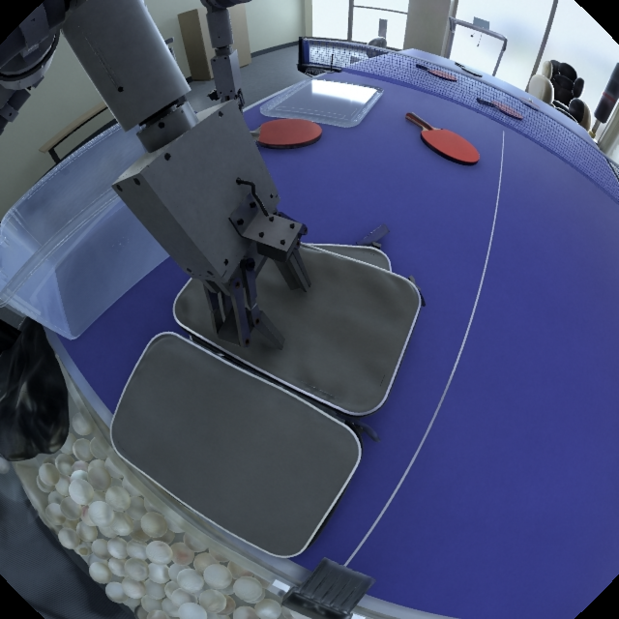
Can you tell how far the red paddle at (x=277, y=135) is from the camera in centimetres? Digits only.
57.5

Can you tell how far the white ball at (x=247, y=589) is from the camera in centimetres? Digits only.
22.2

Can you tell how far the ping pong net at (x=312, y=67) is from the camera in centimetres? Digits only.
92.1

